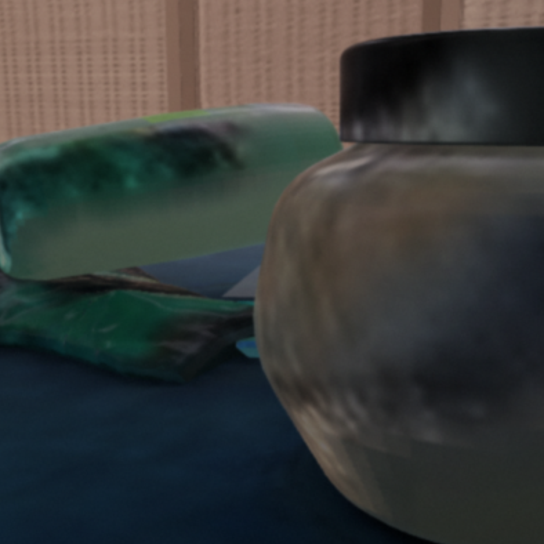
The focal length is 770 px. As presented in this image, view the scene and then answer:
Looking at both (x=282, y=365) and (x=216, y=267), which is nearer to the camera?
(x=282, y=365)

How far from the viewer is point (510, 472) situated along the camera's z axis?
108mm

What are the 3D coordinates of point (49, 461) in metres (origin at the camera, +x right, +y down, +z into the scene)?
(-0.047, 0.041, 0.167)

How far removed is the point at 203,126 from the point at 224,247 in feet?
0.154

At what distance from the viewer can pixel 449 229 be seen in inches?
4.18

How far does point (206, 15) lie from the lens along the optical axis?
1442 mm

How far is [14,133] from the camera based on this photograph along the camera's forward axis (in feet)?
5.575

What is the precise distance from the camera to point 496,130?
11.2cm

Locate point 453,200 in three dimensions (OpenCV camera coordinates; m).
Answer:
(0.026, -0.010, 0.108)

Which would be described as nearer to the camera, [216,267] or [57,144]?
[57,144]

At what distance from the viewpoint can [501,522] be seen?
11.7 cm

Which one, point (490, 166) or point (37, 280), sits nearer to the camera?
point (490, 166)

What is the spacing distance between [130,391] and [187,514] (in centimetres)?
7.3

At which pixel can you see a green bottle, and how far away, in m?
(44, 211), 0.254 m

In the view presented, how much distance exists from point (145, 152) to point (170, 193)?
16mm

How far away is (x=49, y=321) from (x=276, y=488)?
126 millimetres

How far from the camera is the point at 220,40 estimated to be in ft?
4.712

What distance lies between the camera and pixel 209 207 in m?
0.280
